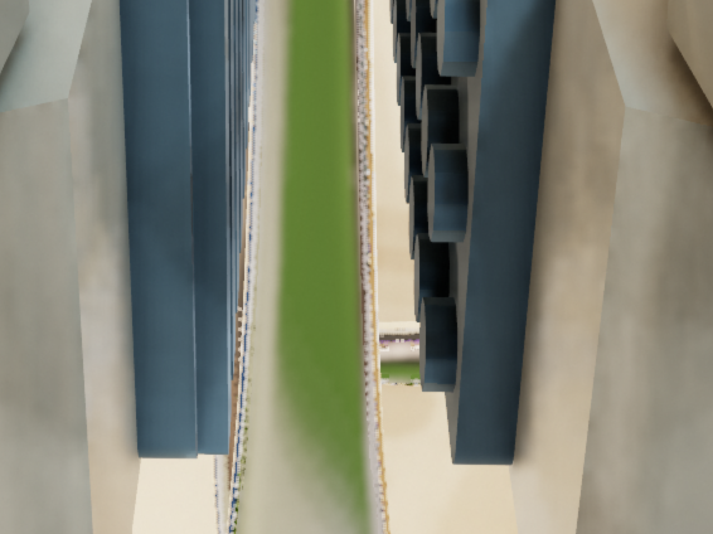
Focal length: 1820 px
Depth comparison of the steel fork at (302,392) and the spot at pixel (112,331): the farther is the steel fork at (302,392).
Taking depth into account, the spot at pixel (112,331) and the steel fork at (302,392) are 7.6 centimeters apart.
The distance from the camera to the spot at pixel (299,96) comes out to 10.5 centimeters.
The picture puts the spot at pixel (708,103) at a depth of 4.1 centimeters.
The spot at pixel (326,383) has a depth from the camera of 12.7 centimeters.
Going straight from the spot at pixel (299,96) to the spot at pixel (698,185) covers 6.5 centimeters.
